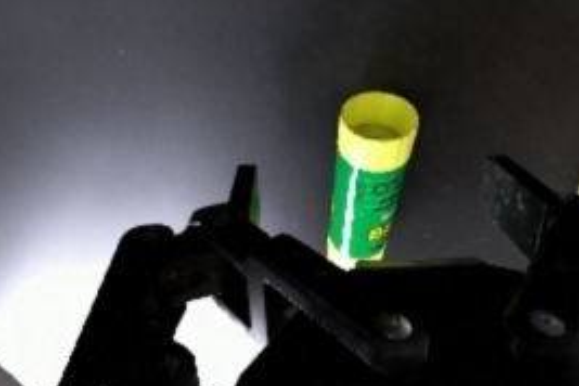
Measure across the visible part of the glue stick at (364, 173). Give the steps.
Real size ≈ 2.7 cm
Endpoints: (336, 170), (402, 179)
Size in pixels = √((402 - 336)² + (179 - 170)²) = 67 px
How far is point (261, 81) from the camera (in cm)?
16.6
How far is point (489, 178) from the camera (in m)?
0.150
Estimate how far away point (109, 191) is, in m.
0.223
